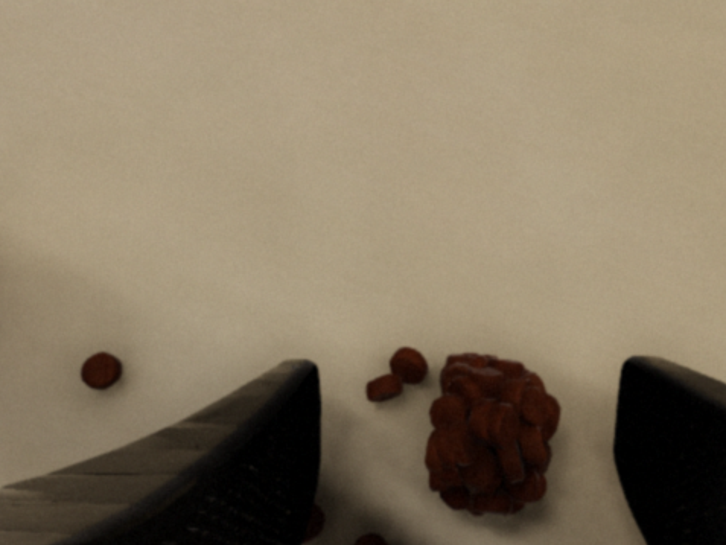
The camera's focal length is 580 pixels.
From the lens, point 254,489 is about seven centimetres away.
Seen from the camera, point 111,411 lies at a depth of thirteen centimetres.
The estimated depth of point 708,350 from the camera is twelve centimetres.
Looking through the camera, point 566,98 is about sixteen centimetres away.
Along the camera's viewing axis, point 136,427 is thirteen centimetres out.
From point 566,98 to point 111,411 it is fourteen centimetres.
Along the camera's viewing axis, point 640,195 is fourteen centimetres out.
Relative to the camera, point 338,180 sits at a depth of fifteen centimetres.
